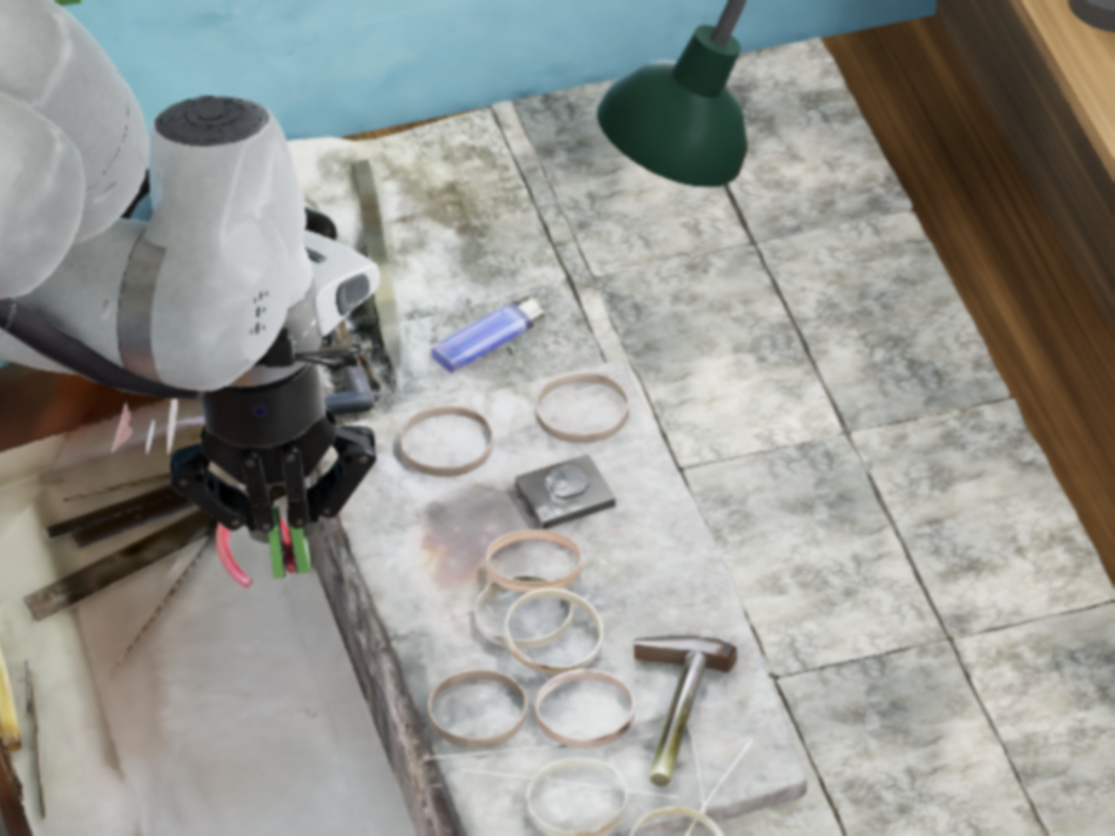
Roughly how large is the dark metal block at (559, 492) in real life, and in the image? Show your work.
Physical size ≈ 5.3 cm
Endpoints: (526, 504), (602, 479)
Size in the image = √((602 - 526)² + (504 - 479)²) = 80 px
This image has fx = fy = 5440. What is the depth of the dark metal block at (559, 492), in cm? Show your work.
Distance from the camera = focal length · physical size / size in the image = 5440 · 5.3 / 80 = 360.4 cm
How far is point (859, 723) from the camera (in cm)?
334.8
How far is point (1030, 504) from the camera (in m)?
3.487
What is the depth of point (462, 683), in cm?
337.1
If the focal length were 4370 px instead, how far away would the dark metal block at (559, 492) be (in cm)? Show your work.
Distance from the camera = focal length · physical size / size in the image = 4370 · 5.3 / 80 = 289.5 cm
